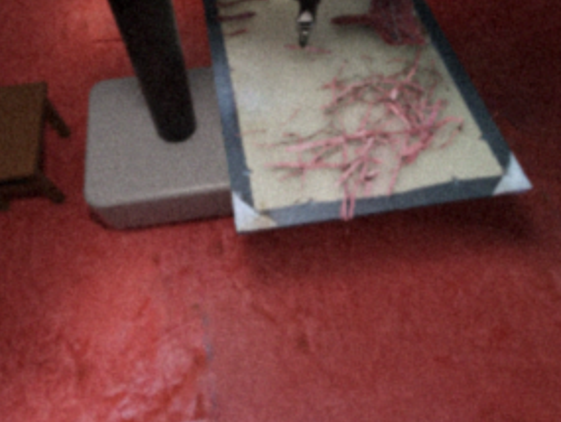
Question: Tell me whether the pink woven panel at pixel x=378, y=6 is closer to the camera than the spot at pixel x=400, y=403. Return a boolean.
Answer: true

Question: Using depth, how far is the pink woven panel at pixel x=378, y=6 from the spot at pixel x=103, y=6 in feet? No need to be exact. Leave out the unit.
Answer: 4

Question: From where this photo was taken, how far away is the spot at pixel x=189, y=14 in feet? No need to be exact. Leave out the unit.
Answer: 5

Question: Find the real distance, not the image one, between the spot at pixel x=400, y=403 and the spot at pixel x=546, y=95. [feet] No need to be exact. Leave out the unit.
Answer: 4

